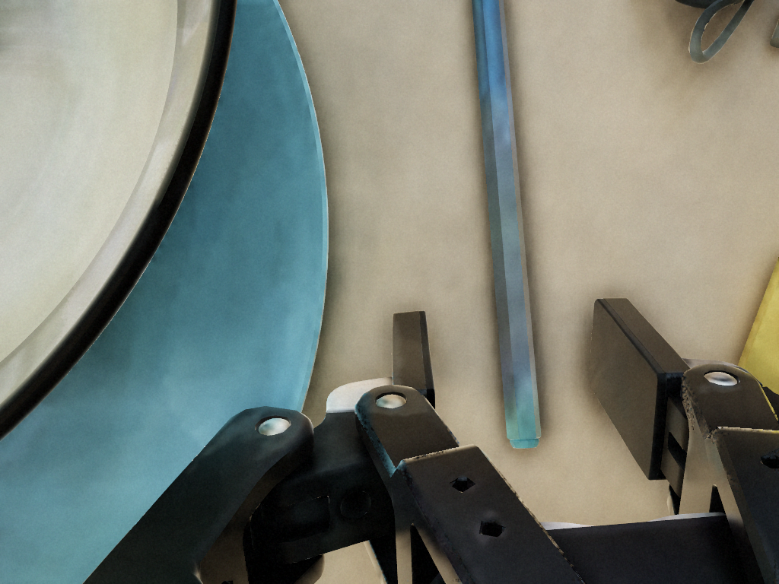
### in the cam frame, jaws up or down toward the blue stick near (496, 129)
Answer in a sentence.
It has to go up to point at the blue stick near (496, 129).

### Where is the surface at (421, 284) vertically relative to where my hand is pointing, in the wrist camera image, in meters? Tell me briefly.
0.009 m up.

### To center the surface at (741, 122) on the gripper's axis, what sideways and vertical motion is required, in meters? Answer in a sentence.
In the gripper's own frame, pointing the fingers straight at the surface at (741, 122) calls for a shift of 0.062 m right and 0.044 m up.

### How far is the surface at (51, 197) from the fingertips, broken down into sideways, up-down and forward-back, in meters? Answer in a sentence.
0.097 m left, 0.032 m up and 0.010 m forward to get there.

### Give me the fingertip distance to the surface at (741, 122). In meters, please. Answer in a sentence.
That's about 0.082 m.

